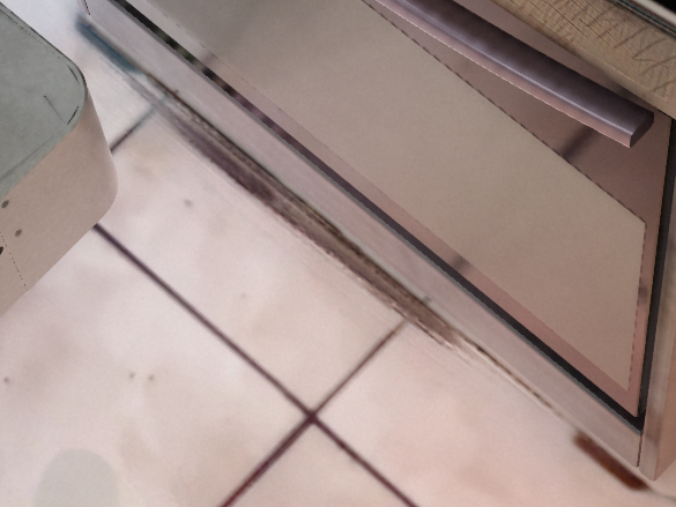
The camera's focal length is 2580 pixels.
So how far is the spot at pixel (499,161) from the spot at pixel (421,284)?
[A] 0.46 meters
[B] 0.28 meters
[A] 0.46 meters
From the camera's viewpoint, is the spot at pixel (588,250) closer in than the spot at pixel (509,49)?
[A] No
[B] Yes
[A] No
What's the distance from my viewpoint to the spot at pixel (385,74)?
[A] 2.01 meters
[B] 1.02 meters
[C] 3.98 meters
[A] 2.01 meters
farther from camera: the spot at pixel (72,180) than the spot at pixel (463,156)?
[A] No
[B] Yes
[B] Yes
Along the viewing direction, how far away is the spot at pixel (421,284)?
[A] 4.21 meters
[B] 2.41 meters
[B] 2.41 meters
